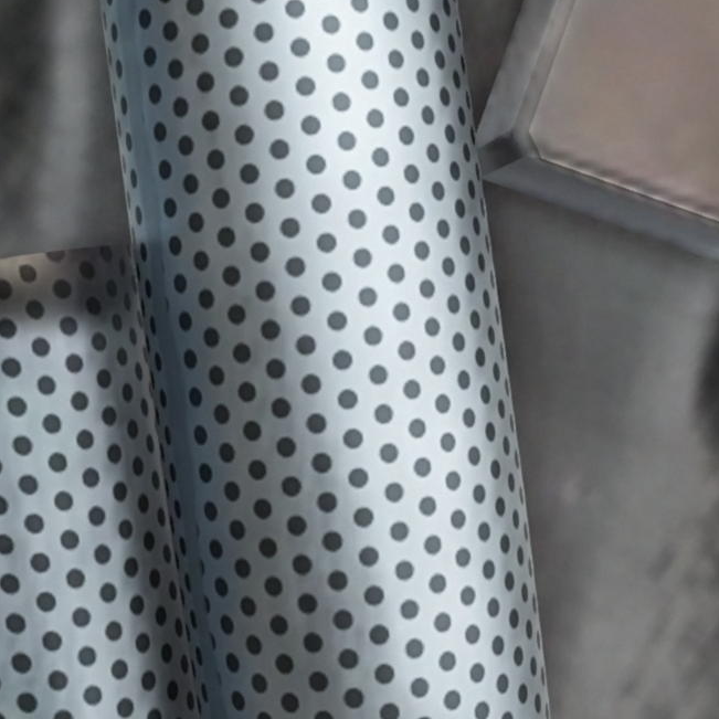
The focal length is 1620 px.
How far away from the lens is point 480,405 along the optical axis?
21.8 cm

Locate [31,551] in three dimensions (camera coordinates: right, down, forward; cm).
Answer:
(-4.3, 2.5, 21.4)

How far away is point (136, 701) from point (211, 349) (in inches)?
1.94

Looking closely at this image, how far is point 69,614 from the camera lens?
21.6 centimetres

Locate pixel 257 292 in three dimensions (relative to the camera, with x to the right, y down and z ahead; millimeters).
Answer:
(-13, -9, 208)

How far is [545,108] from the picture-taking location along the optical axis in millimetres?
222

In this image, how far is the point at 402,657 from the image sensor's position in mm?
210

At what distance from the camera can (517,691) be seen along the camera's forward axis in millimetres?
220

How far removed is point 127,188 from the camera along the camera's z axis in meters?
0.224

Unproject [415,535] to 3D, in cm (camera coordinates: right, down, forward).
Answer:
(0.7, 2.3, 21.0)

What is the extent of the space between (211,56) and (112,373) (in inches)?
1.81

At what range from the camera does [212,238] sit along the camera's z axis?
0.210 meters

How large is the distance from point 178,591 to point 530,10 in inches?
4.03

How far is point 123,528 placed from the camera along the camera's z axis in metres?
0.221

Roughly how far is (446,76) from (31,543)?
8.4 cm

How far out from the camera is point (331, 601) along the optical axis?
0.687 feet
